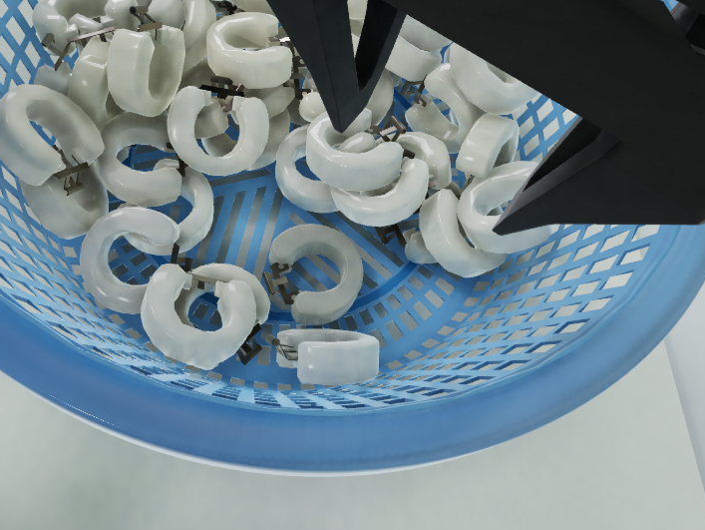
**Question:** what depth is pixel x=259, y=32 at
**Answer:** Somewhere near 26.2 centimetres.

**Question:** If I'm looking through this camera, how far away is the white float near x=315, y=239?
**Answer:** Its depth is about 24.9 centimetres.

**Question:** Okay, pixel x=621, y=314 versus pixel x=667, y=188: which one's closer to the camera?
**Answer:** Pixel x=667, y=188, it seems.

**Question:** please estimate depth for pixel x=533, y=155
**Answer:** 27.5 centimetres or so.

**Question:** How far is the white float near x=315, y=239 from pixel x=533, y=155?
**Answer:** 10.7 centimetres or so.

